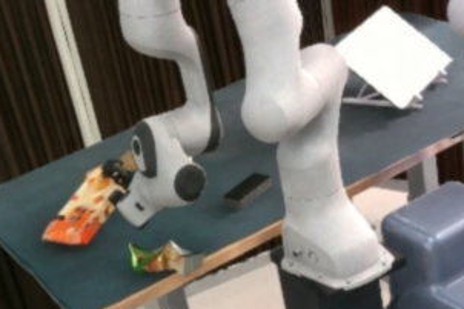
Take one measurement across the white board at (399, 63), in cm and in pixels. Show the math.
Real span ≈ 22.4 cm
Edge pixels: (356, 27), (427, 86)
Span in pixels = √((427 - 356)² + (86 - 27)²) = 92 px
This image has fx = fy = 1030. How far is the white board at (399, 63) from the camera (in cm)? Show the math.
Distance from the camera = focal length · real span / span in pixels = 1030 · 22.4 / 92 = 250.8 cm
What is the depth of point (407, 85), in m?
2.45
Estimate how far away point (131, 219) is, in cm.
203.3
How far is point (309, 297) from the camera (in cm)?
196.2
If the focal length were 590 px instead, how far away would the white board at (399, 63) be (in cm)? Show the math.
Distance from the camera = focal length · real span / span in pixels = 590 · 22.4 / 92 = 143.7 cm
